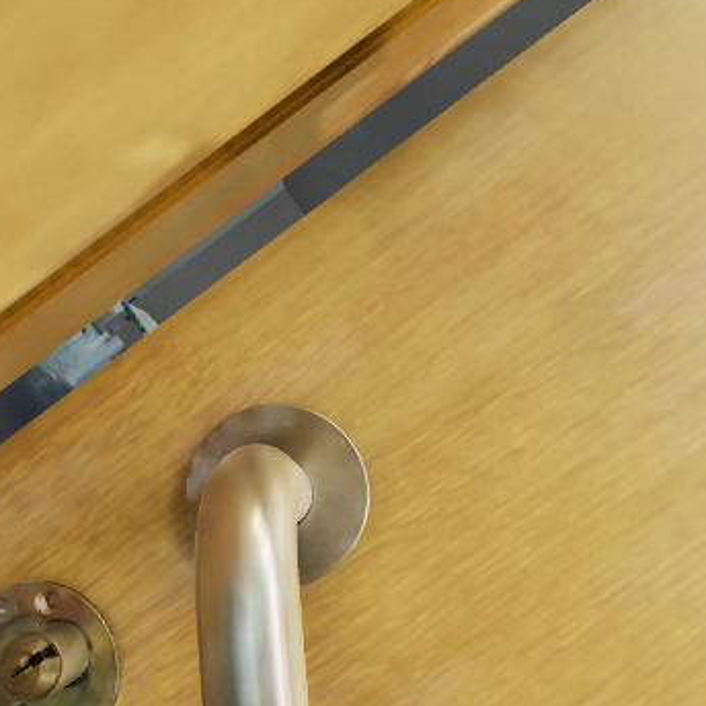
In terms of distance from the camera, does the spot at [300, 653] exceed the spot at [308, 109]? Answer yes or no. No.
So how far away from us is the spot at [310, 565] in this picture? About 129 mm.
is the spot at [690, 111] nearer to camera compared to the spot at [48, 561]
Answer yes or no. No.
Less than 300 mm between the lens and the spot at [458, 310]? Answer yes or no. Yes.
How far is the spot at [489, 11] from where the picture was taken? About 166 mm.
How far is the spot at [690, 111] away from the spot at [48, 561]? About 213 mm.
